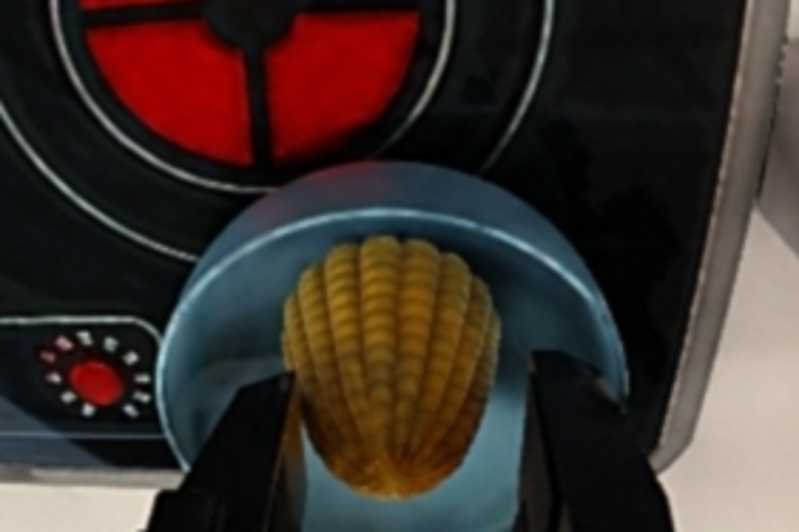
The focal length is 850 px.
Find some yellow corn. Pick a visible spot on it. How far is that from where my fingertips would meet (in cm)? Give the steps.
Where the fingertips would meet: at (411, 443), depth ≈ 14.1 cm
Yellow corn: at (393, 433), depth ≈ 12.4 cm
Ahead = object depth − fingertip depth = 12.4 − 14.1 = -1.7 cm
Right of the fingertips ≈ -0.3 cm
Down from the fingertips ≈ -0.4 cm
Straight-line distance = √(ahead² + right² + down²) = √((-1.7)² + (-0.3)² + (-0.4)²) = 1.8 cm
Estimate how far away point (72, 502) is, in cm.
20.1
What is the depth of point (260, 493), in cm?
11.2
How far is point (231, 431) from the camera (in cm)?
12.2
